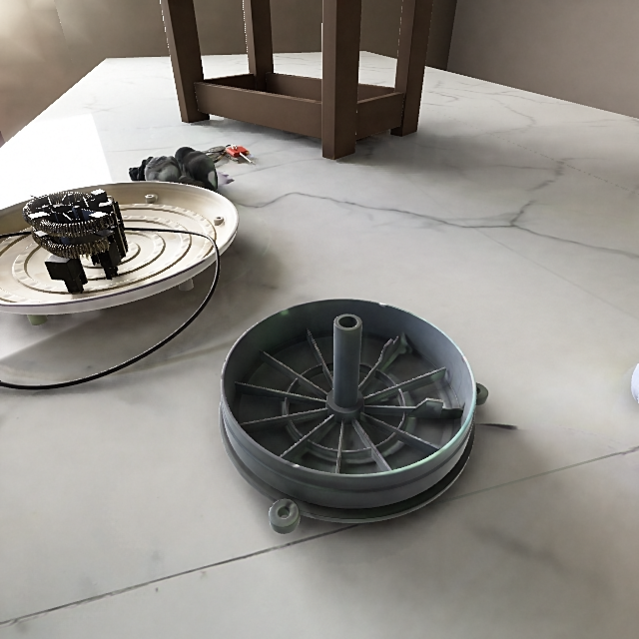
- Can you estimate how far the key ring seen at (x=234, y=156) is from the brown wooden stand seen at (x=279, y=96)?
- 11.6cm
- Can you estimate how far the grey plastic round cap seen at (x=349, y=444) is from the black heating element seen at (x=74, y=227)?
- 20.4cm
- Can you estimate how far the point at (x=43, y=233) is from the point at (x=382, y=393)?
- 22.0cm
- Can you estimate how far the point at (x=358, y=459) is from the point at (x=77, y=289)?
- 20.5cm
- Can you estimate how far the point at (x=220, y=154) is from the point at (x=342, y=87)?
- 17.0cm
- How far from the camera would you say the grey plastic round cap seen at (x=349, y=444) is?
- 18.1cm
- Report the depth value at the brown wooden stand seen at (x=279, y=96).
- 56.1cm
- Which object, the black heating element seen at (x=74, y=227) or the key ring seen at (x=234, y=156), has more distance to the camera?
- the key ring
